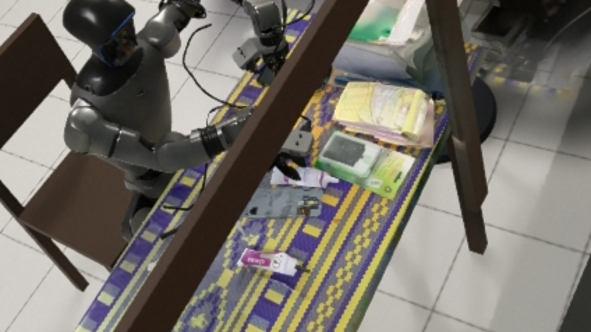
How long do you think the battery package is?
I'd put the battery package at 0.19 meters.
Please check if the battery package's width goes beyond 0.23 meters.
No.
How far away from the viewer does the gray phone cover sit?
That's 1.68 meters.
